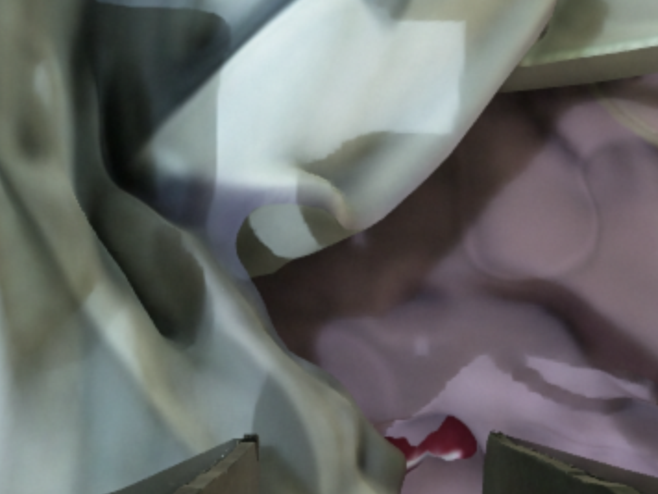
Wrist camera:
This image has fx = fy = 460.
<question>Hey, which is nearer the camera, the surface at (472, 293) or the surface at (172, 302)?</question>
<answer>The surface at (172, 302).</answer>
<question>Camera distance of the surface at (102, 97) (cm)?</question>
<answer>About 11.3 centimetres.</answer>
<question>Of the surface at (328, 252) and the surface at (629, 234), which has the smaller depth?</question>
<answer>The surface at (629, 234).</answer>
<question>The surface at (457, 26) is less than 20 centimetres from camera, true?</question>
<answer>Yes.</answer>
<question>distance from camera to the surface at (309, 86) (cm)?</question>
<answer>About 10.0 centimetres.</answer>
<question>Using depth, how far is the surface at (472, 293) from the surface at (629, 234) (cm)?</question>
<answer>About 4.8 centimetres.</answer>
